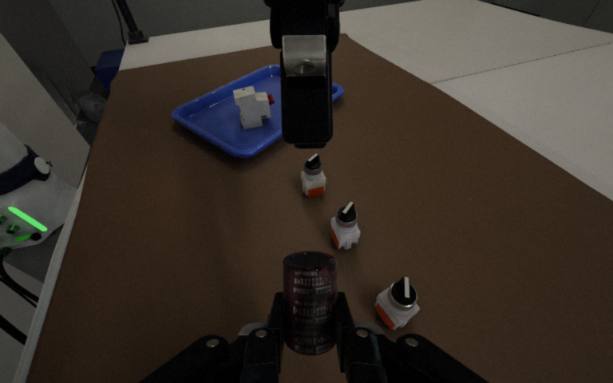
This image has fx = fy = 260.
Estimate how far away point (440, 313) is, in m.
0.307
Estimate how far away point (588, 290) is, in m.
0.320
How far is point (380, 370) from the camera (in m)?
0.085
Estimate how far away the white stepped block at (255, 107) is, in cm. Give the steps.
Real span ≈ 8.2 cm
Endpoints: (250, 86), (260, 125)
Span in the image = √((260 - 250)² + (125 - 86)²) = 40 px
Distance from the camera = focal length × real span / span in the image = 260 × 8.2 / 40 = 53.3 cm
